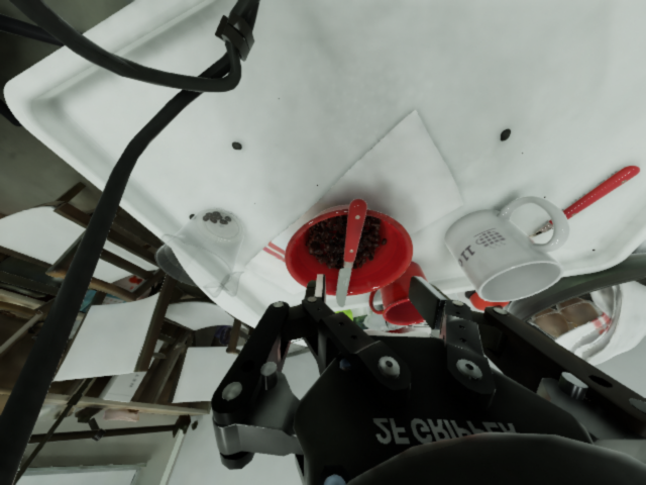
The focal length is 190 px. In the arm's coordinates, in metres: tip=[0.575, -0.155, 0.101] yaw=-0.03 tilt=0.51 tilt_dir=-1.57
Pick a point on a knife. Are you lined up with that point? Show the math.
Knife: at (350, 255)
Where the gripper would land: (357, 236)
Error right in the image ≈ -0.004 m
Error up in the image ≈ -0.031 m
Image right, in the arm's axes = (cos(yaw), sin(yaw)) = (cos(-0.03), sin(-0.03)) = (1.000, -0.030)
Image up, in the arm's axes = (-sin(yaw), cos(yaw)) = (0.030, 1.000)
Move = error right × image right + error up × image up = -0.004 × (1.000, -0.030) + (-0.031) × (0.030, 1.000) = (-0.005, -0.031) m
New position = tip + move = (0.575, -0.155) + (-0.005, -0.031) = (0.570, -0.186) m
Distance to move = √((-0.005)² + (-0.031)²) = 0.031 m
Lined up (within 0.02 m)? 0.031 ≥ 0.02, so no
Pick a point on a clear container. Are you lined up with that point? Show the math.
Clear container: at (214, 258)
Where the gripper would land: (357, 236)
Error right in the image ≈ -0.197 m
Error up in the image ≈ -0.076 m
Image right, in the arm's axes = (cos(yaw), sin(yaw)) = (cos(-0.03), sin(-0.03)) = (1.000, -0.030)
Image up, in the arm's axes = (-sin(yaw), cos(yaw)) = (0.030, 1.000)
Move = error right × image right + error up × image up = -0.197 × (1.000, -0.030) + (-0.076) × (0.030, 1.000) = (-0.199, -0.070) m
New position = tip + move = (0.575, -0.155) + (-0.199, -0.070) = (0.376, -0.225) m
Distance to move = √((-0.199)² + (-0.070)²) = 0.211 m
Lined up (within 0.02 m)? 0.211 ≥ 0.02, so no
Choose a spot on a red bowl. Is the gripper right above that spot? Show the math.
Red bowl: at (362, 279)
Where the gripper would land: (357, 236)
Error right in the image ≈ 0.028 m
Error up in the image ≈ -0.117 m
Image right, in the arm's axes = (cos(yaw), sin(yaw)) = (cos(-0.03), sin(-0.03)) = (1.000, -0.030)
Image up, in the arm's axes = (-sin(yaw), cos(yaw)) = (0.030, 1.000)
Move = error right × image right + error up × image up = 0.028 × (1.000, -0.030) + (-0.117) × (0.030, 1.000) = (0.024, -0.118) m
New position = tip + move = (0.575, -0.155) + (0.024, -0.118) = (0.599, -0.273) m
Distance to move = √(0.024² + (-0.118)²) = 0.120 m
Lined up (within 0.02 m)? 0.120 ≥ 0.02, so no
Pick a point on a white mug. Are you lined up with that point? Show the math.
White mug: at (515, 269)
Where the gripper would land: (357, 236)
Error right in the image ≈ 0.222 m
Error up in the image ≈ -0.066 m
Image right, in the arm's axes = (cos(yaw), sin(yaw)) = (cos(-0.03), sin(-0.03)) = (1.000, -0.030)
Image up, in the arm's axes = (-sin(yaw), cos(yaw)) = (0.030, 1.000)
Move = error right × image right + error up × image up = 0.222 × (1.000, -0.030) + (-0.066) × (0.030, 1.000) = (0.220, -0.073) m
New position = tip + move = (0.575, -0.155) + (0.220, -0.073) = (0.795, -0.228) m
Distance to move = √(0.220² + (-0.073)²) = 0.232 m
Lined up (within 0.02 m)? 0.232 ≥ 0.02, so no
